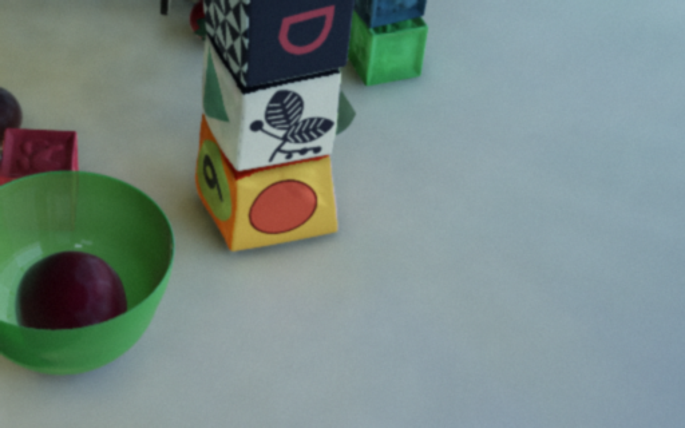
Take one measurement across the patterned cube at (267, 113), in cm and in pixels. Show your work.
Real span ≈ 10.4 cm
Opposite edges: (202, 96), (339, 133)
Apparent span = √((339 - 202)² + (133 - 96)²) = 142 px
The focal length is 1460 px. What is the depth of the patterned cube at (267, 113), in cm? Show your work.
Depth = focal length × real span / apparent span = 1460 × 10.4 / 142 = 106.9 cm
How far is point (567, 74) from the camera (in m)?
1.31
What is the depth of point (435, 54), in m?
1.32
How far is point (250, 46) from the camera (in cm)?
97.4
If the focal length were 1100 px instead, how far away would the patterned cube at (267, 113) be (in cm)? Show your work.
Depth = focal length × real span / apparent span = 1100 × 10.4 / 142 = 80.6 cm
